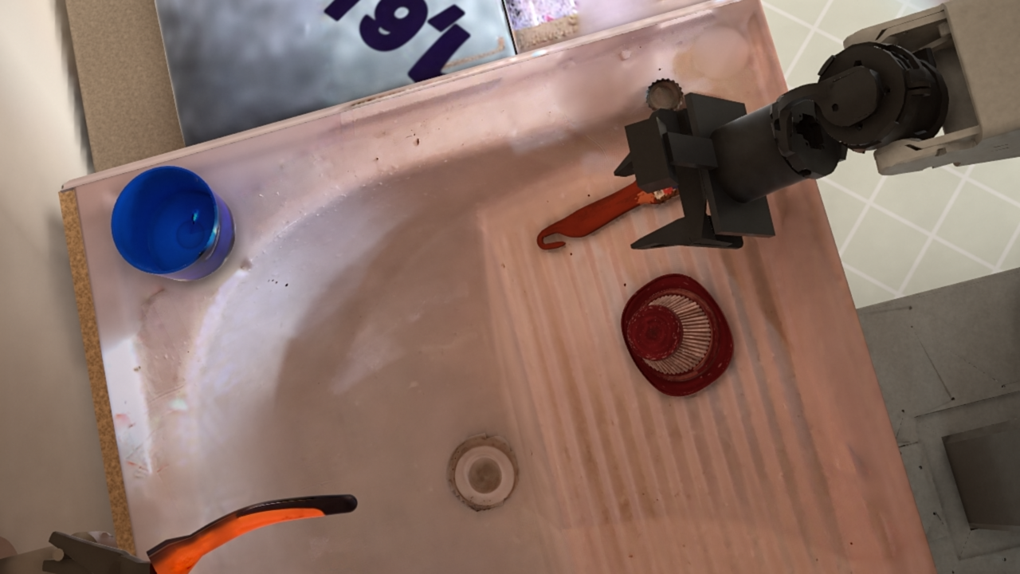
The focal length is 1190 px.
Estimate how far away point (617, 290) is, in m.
1.086
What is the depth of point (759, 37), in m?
1.038
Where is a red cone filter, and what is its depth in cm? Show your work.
Pixel: (680, 359)
Edge pixels: (644, 285), (710, 384)
Apparent size = sqrt((710 - 644)^2 + (384 - 285)^2) = 119 px
Actual size ≈ 10.7 cm
Depth = focal length * actual size / apparent size = 1190 * 10.7 / 119 = 107.0 cm
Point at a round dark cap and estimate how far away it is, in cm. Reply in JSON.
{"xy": [663, 98], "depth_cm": 103.8}
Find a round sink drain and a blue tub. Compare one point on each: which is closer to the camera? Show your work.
Round sink drain: pixel (481, 468), depth ≈ 126.3 cm
Blue tub: pixel (190, 245), depth ≈ 107.2 cm
Depths: 107.2 < 126.3
Closer to the camera: blue tub
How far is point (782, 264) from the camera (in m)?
1.014
